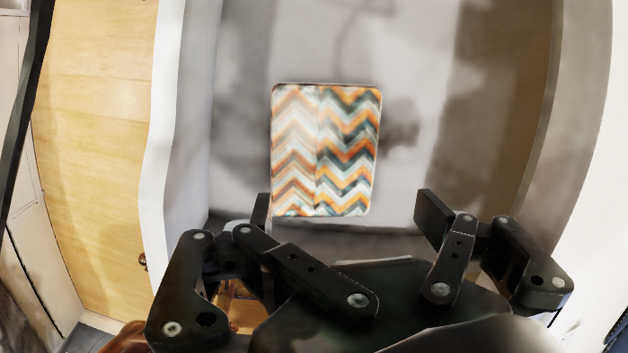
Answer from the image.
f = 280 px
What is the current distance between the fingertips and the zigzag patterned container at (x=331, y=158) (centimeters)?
about 4.4 centimeters

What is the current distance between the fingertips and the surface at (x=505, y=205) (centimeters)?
about 21.8 centimeters

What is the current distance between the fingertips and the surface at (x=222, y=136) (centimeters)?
about 10.6 centimeters

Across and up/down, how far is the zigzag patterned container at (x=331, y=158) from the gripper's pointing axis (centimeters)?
left: 0.2 centimeters, up: 1.1 centimeters

